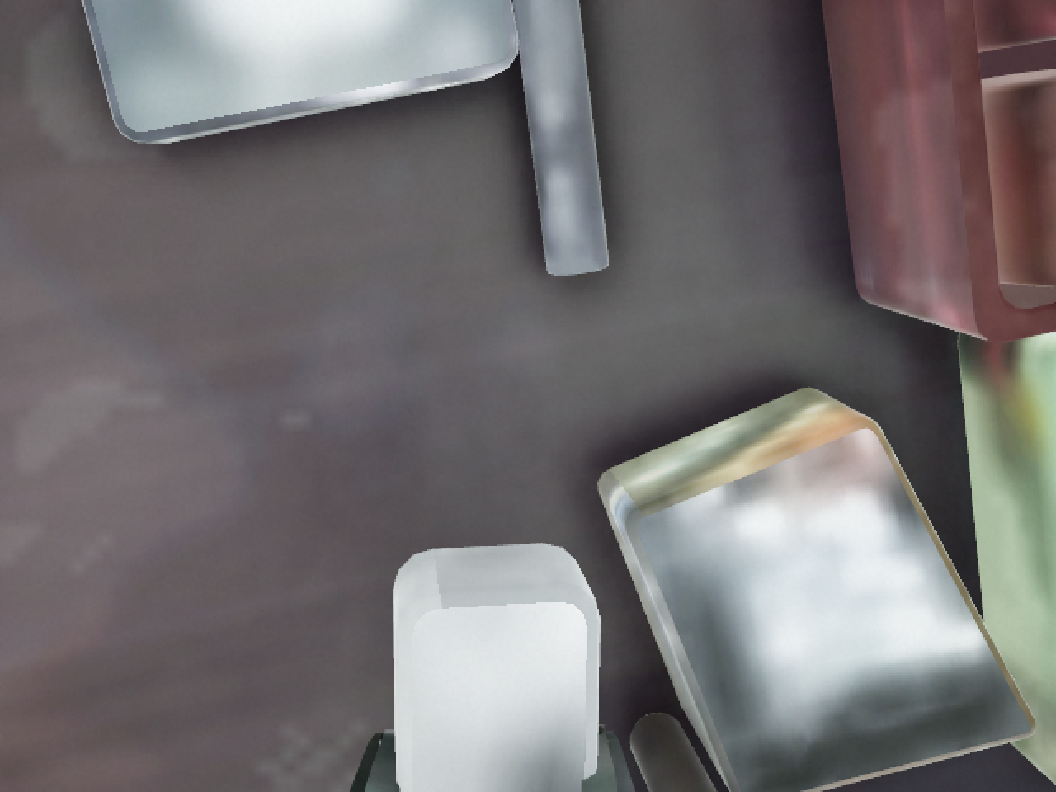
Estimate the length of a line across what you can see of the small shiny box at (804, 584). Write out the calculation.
Real size ≈ 6.0 cm
Edges: (734, 416), (883, 775)
Apparent size = √((883 − 734)² + (775 − 416)²) = 389 px
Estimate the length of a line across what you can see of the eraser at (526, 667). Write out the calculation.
Real size ≈ 1.9 cm
Edges: (394, 667), (598, 667)
Apparent size = 598 − 394 = 204 px
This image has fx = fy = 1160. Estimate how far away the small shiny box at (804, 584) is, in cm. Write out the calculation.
Depth = focal length × real size / apparent size = 1160 × 6.0 / 389 = 17.9 cm
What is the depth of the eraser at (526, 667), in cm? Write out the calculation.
Depth = focal length × real size / apparent size = 1160 × 1.9 / 204 = 10.8 cm
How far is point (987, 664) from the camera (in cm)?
17.9
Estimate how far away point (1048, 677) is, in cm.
19.1
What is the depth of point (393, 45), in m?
0.161
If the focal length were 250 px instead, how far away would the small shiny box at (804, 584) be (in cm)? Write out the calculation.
Depth = focal length × real size / apparent size = 250 × 6.0 / 389 = 3.9 cm
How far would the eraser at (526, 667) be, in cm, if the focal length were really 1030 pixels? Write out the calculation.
Depth = focal length × real size / apparent size = 1030 × 1.9 / 204 = 9.6 cm
